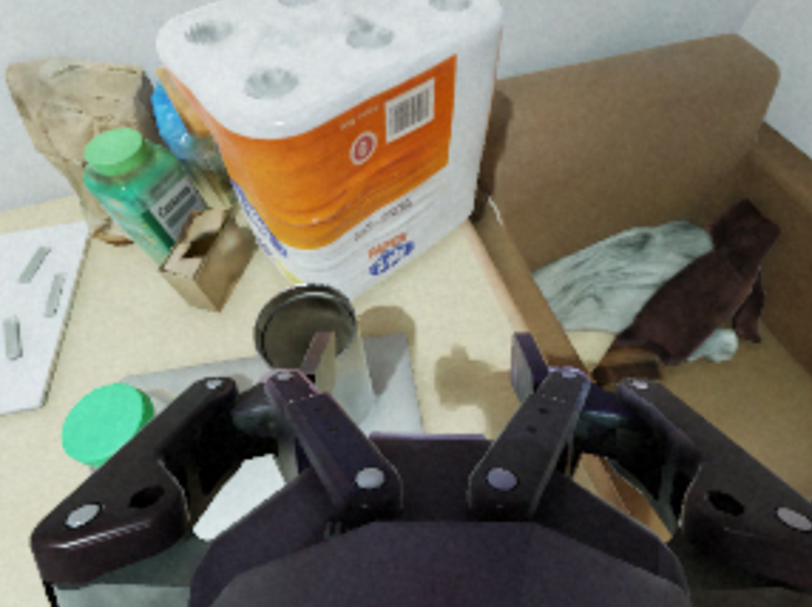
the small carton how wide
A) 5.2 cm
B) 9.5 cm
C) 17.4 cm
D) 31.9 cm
B
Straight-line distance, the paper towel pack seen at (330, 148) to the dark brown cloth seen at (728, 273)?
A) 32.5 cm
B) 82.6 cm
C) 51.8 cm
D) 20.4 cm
B
